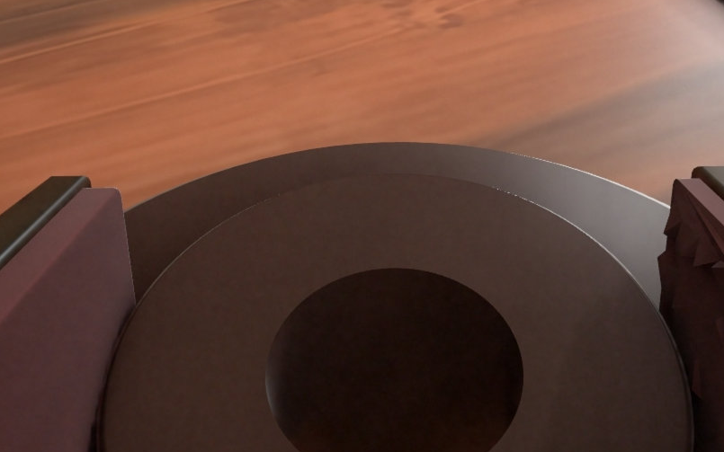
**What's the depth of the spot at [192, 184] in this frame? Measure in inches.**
about 4.6 inches

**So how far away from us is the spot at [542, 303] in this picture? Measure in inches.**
about 2.9 inches

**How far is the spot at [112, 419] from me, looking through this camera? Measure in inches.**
about 2.7 inches

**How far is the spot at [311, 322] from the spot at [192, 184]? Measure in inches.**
about 1.8 inches

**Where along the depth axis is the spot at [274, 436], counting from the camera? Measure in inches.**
about 2.6 inches

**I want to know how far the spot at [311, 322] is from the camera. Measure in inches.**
about 3.1 inches

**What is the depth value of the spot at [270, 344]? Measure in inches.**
about 2.8 inches

